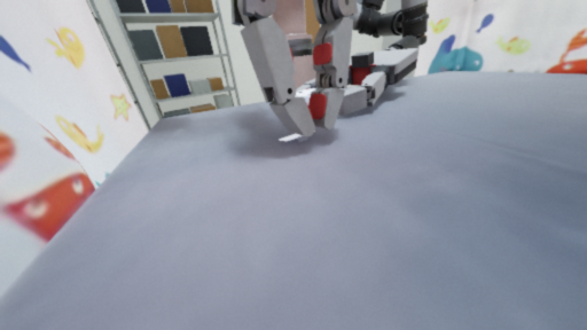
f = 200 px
* **camera depth of the spot at pixel (298, 61):** 59.1 cm
* **farthest of the spot at pixel (335, 115) and the spot at pixel (425, 0):** the spot at pixel (425, 0)
* **farther one between the spot at pixel (287, 59) and the spot at pixel (307, 59):** the spot at pixel (307, 59)
